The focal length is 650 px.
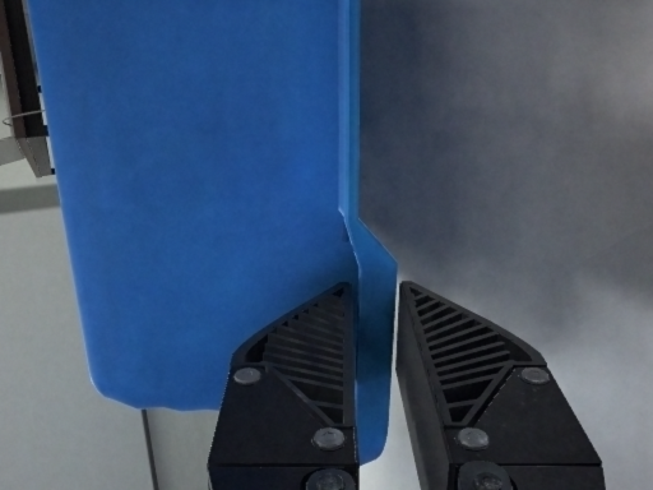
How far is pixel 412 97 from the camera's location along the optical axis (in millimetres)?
255

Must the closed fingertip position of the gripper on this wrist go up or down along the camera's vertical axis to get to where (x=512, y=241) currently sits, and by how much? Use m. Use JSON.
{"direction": "up", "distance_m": 0.023}

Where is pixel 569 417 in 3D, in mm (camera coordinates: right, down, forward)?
(42, 30, 113)

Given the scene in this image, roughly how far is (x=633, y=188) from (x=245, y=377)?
0.11m

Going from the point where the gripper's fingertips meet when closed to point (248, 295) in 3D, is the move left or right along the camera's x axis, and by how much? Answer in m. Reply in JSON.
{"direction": "left", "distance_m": 0.033}

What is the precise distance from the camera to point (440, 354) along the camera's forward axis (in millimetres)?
134

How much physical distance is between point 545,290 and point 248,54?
11.5 centimetres

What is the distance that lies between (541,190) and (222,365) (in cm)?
10.6

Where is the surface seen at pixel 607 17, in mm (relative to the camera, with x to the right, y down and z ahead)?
(70, -57, 163)

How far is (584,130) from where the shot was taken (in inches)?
6.93

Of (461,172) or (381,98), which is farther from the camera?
(381,98)

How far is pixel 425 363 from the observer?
13.1cm

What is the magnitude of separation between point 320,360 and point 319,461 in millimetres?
31

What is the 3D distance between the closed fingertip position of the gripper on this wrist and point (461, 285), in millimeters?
82

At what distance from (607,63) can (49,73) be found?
136 mm

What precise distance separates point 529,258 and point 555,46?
6.4 cm

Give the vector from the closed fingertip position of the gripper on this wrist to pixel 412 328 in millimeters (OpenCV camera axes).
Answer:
(6, -3, -27)

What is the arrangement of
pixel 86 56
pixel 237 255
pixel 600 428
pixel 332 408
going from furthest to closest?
pixel 600 428, pixel 237 255, pixel 86 56, pixel 332 408

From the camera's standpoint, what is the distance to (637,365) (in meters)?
0.17

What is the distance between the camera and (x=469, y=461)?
0.336ft

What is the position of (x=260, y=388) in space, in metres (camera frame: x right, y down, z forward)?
(-0.012, 0.027, 0.122)

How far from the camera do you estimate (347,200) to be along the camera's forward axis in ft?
0.49

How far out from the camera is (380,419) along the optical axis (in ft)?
0.58

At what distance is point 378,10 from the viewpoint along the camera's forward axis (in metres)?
0.27

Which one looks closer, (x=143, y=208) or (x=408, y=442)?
(x=143, y=208)

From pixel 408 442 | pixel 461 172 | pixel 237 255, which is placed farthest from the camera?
pixel 408 442

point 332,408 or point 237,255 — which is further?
point 237,255
